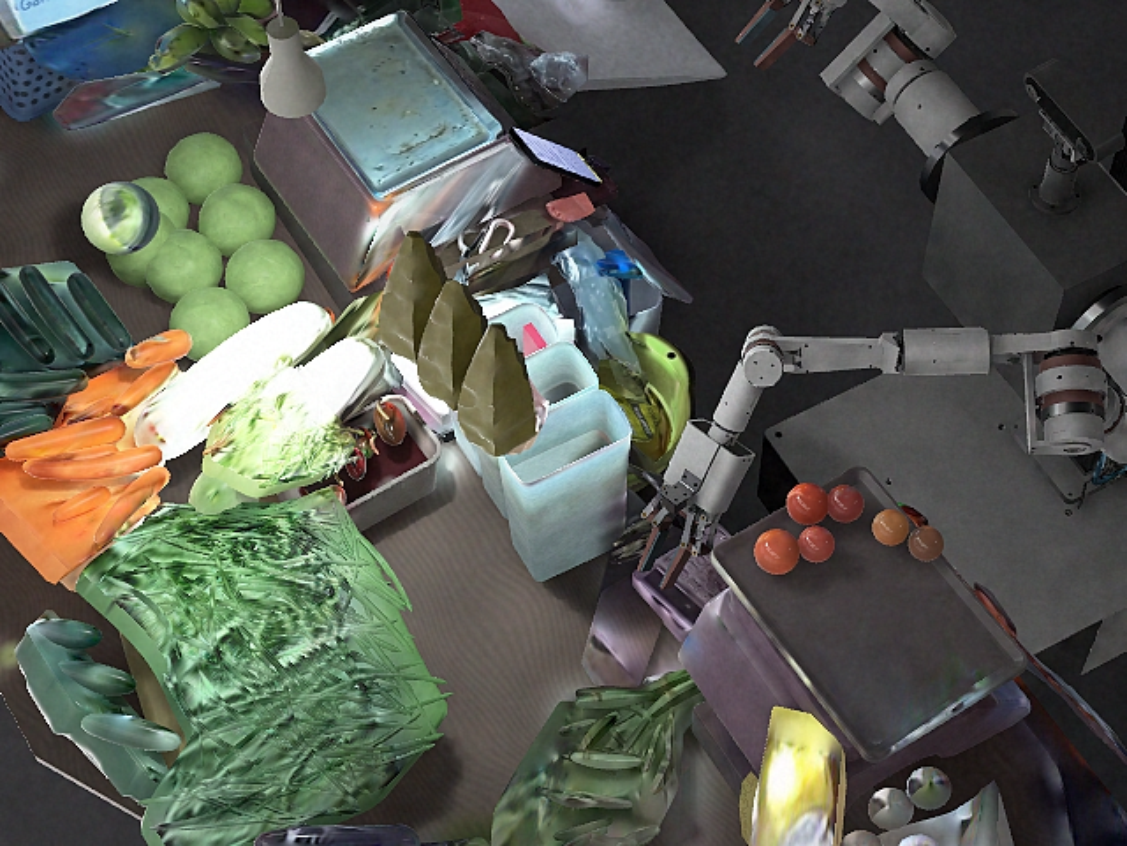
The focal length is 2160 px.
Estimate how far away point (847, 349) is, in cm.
247.5
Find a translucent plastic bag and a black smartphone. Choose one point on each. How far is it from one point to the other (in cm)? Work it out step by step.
Translucent plastic bag: pixel (592, 286), depth ≈ 298.0 cm
Black smartphone: pixel (546, 159), depth ≈ 291.0 cm
Gap across the image ≈ 17.8 cm
Depth gap = 298.0 - 291.0 = 7.0 cm
Distance = sqrt(gap across the image^2 + depth gap^2) = sqrt(17.8^2 + 7.0^2) = 19.1 cm
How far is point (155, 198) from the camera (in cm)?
302.3
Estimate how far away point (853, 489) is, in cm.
249.9
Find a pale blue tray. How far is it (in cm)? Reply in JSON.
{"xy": [391, 143], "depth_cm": 283.3}
